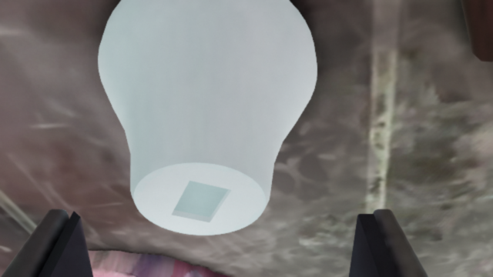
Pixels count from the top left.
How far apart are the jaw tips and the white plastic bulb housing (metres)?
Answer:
Around 0.030 m, I'd say.
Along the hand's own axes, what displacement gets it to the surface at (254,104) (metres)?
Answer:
It's 0.007 m to the right, 0.026 m up and 0.017 m forward.
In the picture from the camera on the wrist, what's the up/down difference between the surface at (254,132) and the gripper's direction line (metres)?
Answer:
Just 0.022 m up.
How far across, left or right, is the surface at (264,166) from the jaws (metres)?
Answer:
Something like 0.009 m to the right.
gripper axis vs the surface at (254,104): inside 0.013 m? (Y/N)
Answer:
N
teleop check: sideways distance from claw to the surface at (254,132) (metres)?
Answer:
Just about 0.007 m to the right.
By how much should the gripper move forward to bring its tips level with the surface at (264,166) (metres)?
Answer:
I'd say 0.009 m.
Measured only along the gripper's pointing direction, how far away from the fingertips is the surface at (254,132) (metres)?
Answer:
About 0.012 m along the axis.
